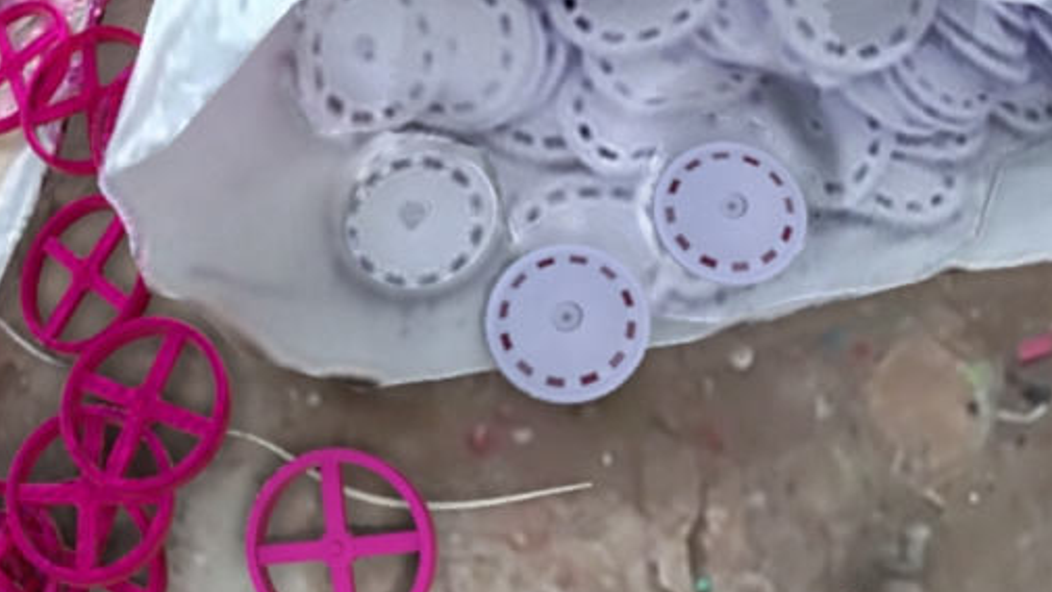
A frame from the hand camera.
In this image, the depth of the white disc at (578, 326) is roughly 254 mm.
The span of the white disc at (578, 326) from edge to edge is 52 mm.
